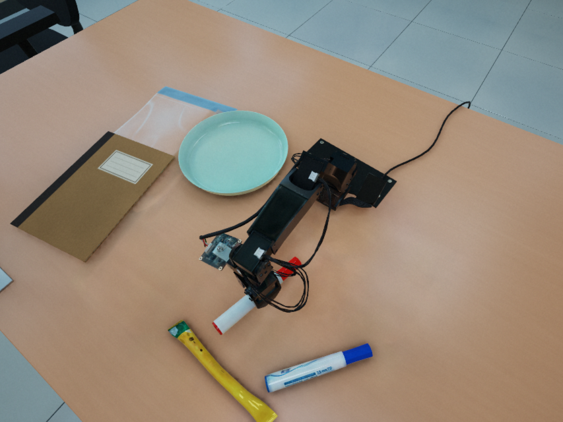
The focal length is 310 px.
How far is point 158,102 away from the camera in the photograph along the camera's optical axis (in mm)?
624

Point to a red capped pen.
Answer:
(245, 306)

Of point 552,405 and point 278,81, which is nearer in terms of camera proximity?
point 552,405

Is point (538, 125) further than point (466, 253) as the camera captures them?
Yes

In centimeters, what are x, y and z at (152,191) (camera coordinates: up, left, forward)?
(3.2, 20.8, 51.2)

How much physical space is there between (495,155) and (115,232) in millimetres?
633

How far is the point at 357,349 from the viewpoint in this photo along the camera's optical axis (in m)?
0.358

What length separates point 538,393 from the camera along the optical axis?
336 mm

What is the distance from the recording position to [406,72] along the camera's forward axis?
1.781 m

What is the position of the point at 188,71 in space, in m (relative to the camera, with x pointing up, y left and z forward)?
(0.300, 0.198, 0.673)

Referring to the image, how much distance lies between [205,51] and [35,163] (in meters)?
0.406

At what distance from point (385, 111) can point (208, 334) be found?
0.491m

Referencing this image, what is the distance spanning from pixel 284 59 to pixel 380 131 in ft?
0.944

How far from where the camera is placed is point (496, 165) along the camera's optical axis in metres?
0.504

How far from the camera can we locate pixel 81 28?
1242 millimetres

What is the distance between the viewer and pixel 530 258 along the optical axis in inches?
16.43

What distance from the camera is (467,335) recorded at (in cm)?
37.2

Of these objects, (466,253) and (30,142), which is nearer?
(466,253)

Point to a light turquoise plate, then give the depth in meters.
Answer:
(230, 164), 0.529 meters
